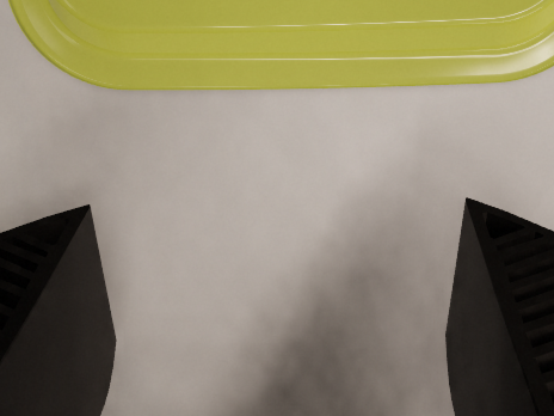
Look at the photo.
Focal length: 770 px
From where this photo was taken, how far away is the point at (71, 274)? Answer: I'd estimate 9.0 centimeters.
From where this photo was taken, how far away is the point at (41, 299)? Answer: I'd estimate 8.2 centimeters.
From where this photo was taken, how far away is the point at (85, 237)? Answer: I'd estimate 9.5 centimeters.
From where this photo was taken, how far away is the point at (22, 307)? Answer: I'd estimate 8.1 centimeters.
